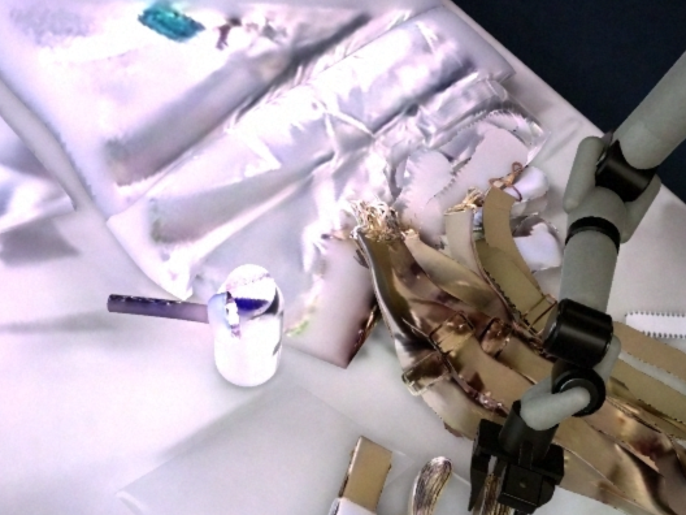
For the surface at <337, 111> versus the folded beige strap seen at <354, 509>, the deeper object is the surface at <337, 111>.
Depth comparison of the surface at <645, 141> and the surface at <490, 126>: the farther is the surface at <490, 126>.
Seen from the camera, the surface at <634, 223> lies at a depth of 4.0 feet.
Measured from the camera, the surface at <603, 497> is 4.0 feet away.
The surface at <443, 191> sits 4.5 feet from the camera.
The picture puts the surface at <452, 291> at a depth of 4.2 feet.
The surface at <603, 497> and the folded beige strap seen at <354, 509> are 1.0 feet apart.
